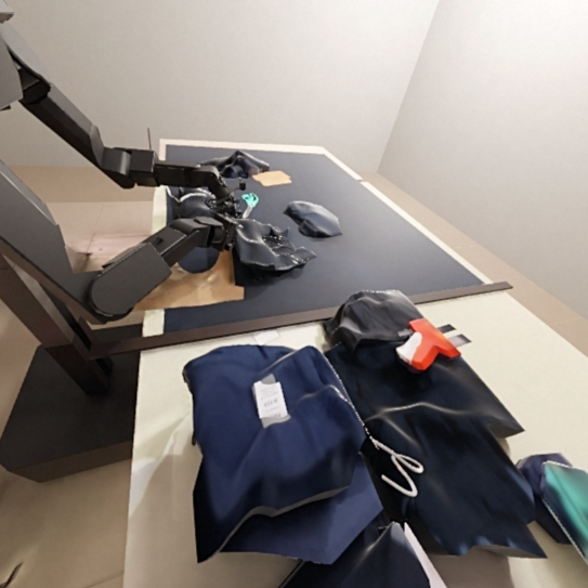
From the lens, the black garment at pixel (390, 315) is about 68 cm away.
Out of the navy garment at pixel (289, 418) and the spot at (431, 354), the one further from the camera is the spot at (431, 354).
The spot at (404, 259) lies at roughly 108 cm from the camera.
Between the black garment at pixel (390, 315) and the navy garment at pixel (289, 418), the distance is 42 cm.
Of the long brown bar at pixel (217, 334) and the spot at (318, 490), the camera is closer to the spot at (318, 490).
